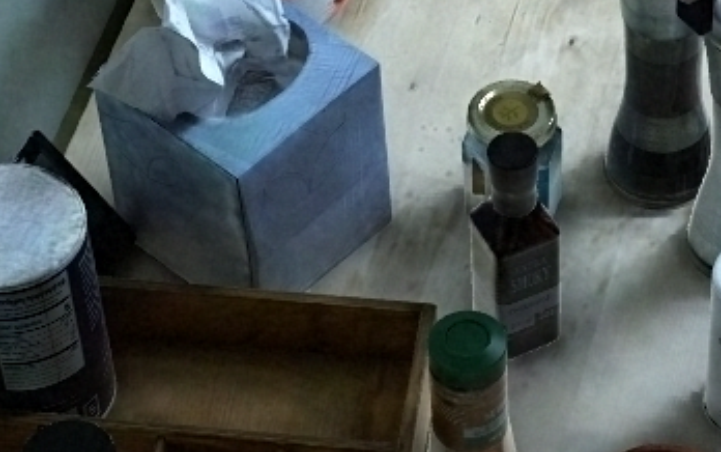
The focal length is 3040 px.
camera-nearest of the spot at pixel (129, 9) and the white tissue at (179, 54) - The white tissue at (179, 54)
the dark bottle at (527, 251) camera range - 1.6m
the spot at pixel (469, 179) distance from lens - 1.7m
